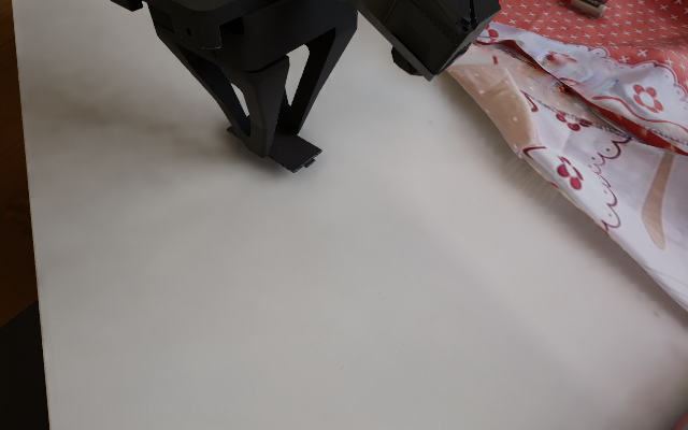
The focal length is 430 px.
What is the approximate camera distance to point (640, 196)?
0.269m

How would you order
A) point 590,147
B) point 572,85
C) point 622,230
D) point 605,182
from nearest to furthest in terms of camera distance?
point 622,230 → point 605,182 → point 590,147 → point 572,85

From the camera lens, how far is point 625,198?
26.5 cm

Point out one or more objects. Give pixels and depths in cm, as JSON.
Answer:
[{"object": "black battery cover", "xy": [287, 147], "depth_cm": 24.8}]

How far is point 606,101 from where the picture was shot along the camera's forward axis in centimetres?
30.4

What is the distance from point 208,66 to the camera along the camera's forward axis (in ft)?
0.689

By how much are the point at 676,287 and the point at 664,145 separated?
0.103 metres

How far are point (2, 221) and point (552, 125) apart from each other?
1.253 m

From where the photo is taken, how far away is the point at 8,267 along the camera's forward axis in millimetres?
999

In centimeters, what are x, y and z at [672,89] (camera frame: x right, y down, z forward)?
(24.4, -9.3, 32.1)

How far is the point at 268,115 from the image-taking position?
0.202 meters

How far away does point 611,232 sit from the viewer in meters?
0.237

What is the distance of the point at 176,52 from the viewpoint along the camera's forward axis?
200 millimetres

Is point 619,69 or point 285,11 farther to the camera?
point 619,69

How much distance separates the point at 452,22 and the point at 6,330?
82.7cm

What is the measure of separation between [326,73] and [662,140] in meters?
0.222

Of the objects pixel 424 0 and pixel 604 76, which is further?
pixel 604 76

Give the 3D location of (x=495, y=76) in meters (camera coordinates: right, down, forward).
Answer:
(0.110, -0.100, 0.314)
